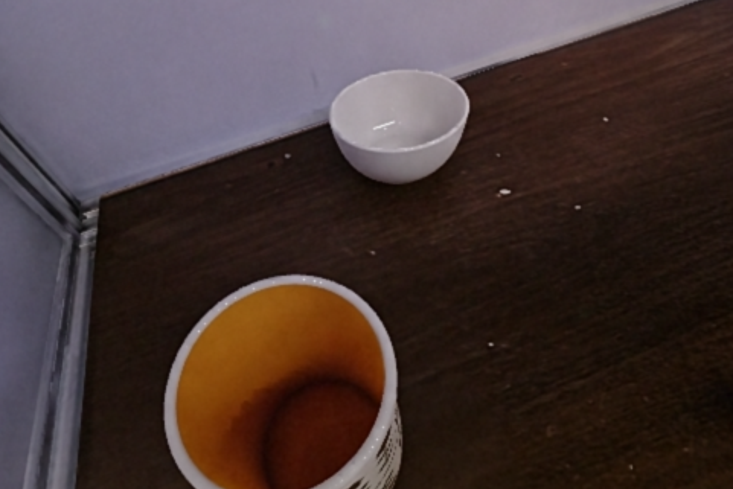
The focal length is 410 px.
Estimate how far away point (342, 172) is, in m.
0.399
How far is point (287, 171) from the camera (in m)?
0.413
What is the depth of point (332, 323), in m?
0.201
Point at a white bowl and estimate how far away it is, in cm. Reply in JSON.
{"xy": [390, 124], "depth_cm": 40.7}
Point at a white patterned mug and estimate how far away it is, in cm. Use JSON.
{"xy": [278, 384], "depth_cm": 24.9}
